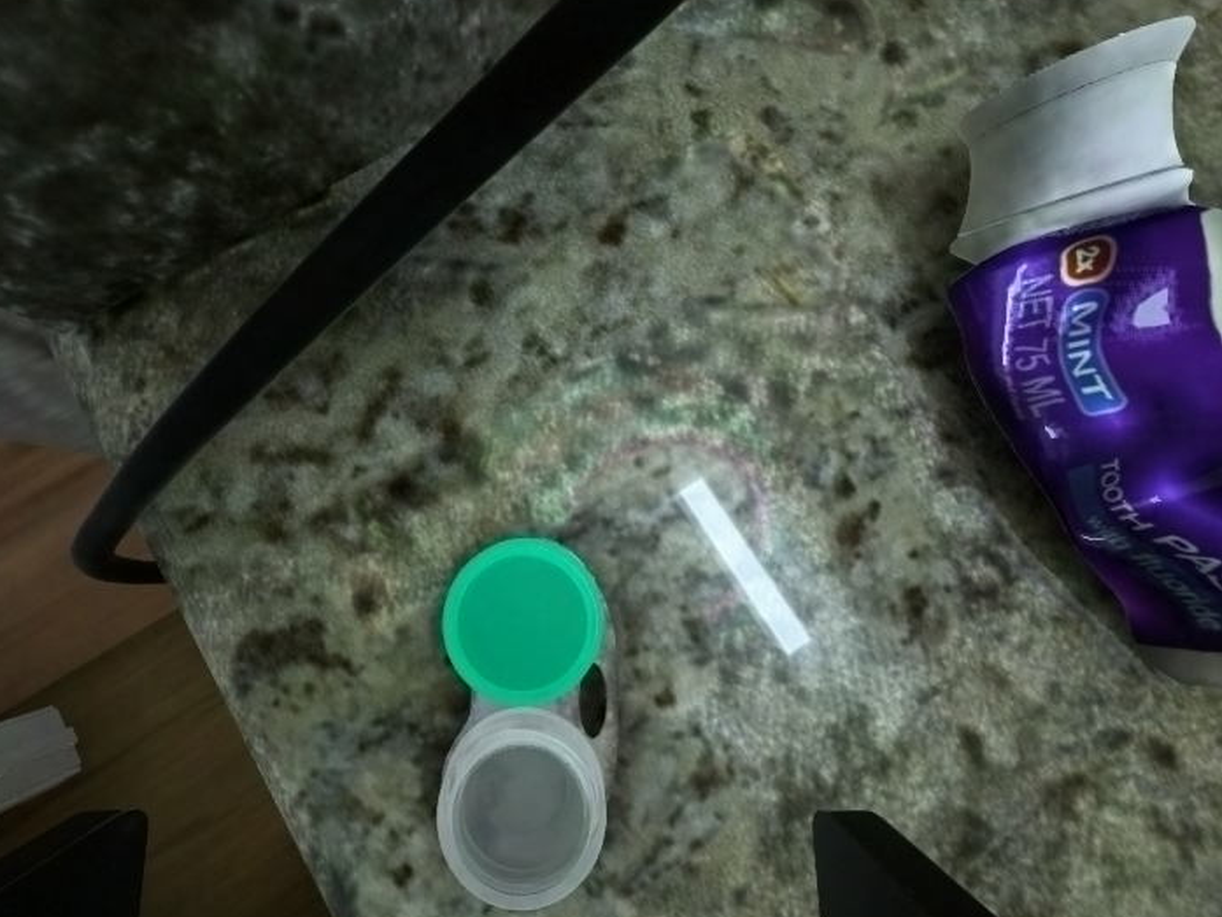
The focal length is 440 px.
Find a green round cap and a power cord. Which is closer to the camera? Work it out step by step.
Green round cap: pixel (516, 619), depth ≈ 8.3 cm
Power cord: pixel (283, 335), depth ≈ 5.3 cm
Compare the depths: 5.3 < 8.3
Answer: power cord
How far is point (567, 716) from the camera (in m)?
0.089
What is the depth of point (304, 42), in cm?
8.7
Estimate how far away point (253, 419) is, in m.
0.106
